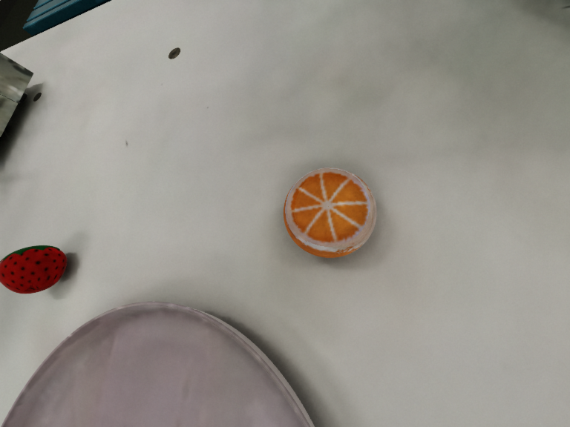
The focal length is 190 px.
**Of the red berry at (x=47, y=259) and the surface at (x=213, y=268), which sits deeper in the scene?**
the red berry at (x=47, y=259)

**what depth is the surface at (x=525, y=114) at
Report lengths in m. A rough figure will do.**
0.12 m

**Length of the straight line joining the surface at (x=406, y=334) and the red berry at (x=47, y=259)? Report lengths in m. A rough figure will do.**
0.30 m

